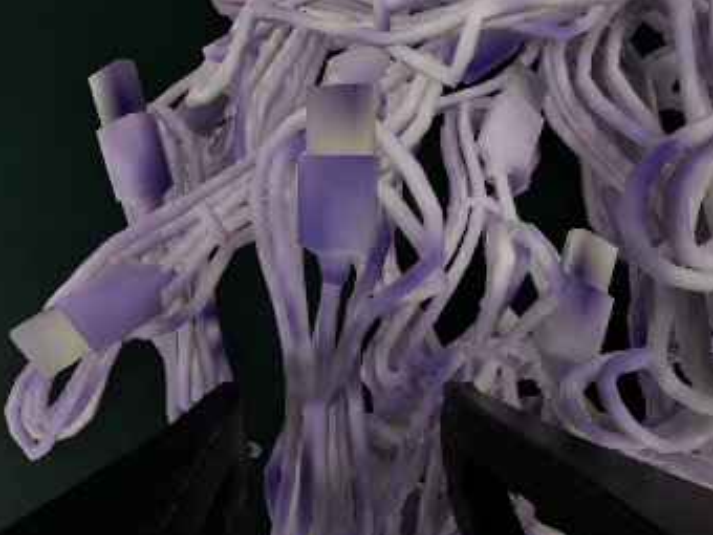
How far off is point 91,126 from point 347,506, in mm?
121 millimetres.
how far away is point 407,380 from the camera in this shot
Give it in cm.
11.3 centimetres.
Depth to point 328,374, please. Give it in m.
0.090 metres.
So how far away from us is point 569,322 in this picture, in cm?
10.4 centimetres.
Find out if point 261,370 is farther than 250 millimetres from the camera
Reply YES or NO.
NO.
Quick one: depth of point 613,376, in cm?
9.6 centimetres.
